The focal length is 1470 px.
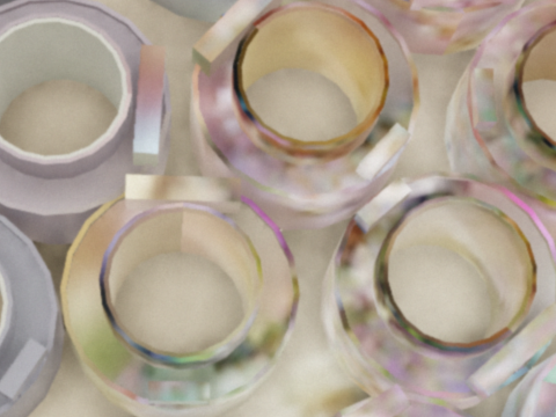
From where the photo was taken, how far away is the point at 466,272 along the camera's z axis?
1.248 feet

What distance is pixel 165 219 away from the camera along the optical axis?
0.343m

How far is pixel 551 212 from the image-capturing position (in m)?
0.362

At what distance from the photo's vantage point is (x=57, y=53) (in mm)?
368

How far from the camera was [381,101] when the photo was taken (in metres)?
0.350

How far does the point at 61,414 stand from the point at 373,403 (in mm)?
81

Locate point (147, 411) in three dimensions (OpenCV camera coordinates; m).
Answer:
(-0.031, 0.048, 0.348)

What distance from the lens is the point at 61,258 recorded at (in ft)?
1.223

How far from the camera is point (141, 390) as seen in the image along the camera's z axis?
0.339 meters

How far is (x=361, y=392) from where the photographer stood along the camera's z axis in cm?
37.0

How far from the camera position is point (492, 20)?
381mm

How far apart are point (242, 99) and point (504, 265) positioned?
0.250 feet

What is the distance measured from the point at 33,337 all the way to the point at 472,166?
118 mm

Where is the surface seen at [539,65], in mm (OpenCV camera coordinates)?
(68, -37, 385)

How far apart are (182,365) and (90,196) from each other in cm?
4.8

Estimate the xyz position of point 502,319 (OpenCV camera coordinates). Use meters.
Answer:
(0.055, 0.027, 0.360)
